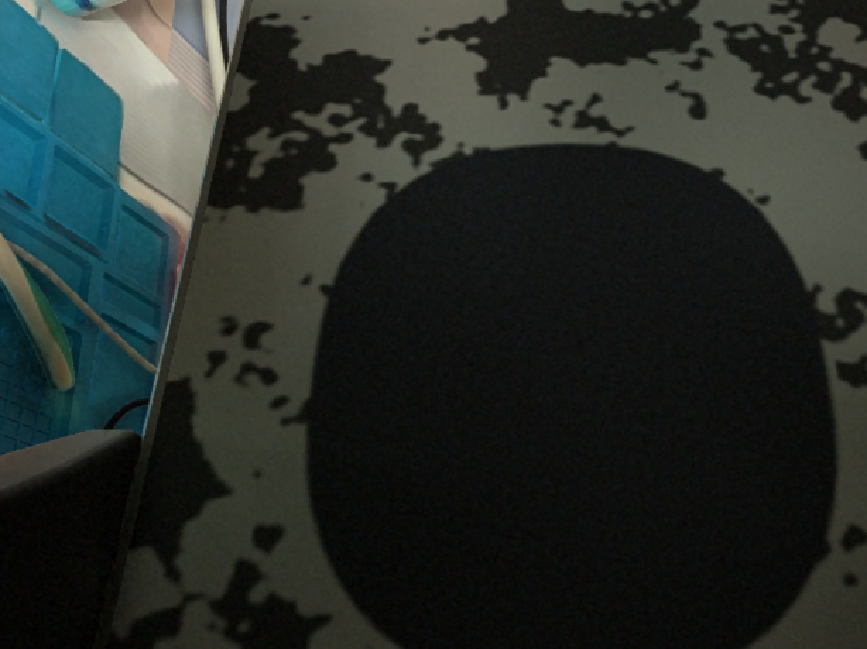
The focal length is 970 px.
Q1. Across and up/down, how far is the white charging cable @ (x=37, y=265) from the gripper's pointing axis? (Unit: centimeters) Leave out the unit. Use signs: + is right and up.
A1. (-20.2, -5.1)

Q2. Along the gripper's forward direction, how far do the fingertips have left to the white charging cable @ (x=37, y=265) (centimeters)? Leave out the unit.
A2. 30.1

